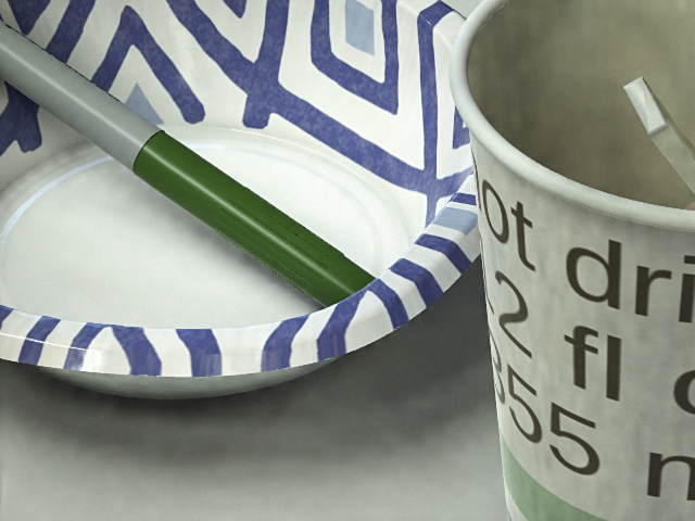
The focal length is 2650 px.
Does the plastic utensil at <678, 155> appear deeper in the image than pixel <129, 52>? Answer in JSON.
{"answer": false}
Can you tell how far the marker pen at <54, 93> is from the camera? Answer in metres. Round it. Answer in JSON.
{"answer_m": 0.58}
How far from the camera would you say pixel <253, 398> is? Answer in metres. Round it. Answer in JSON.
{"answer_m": 0.56}
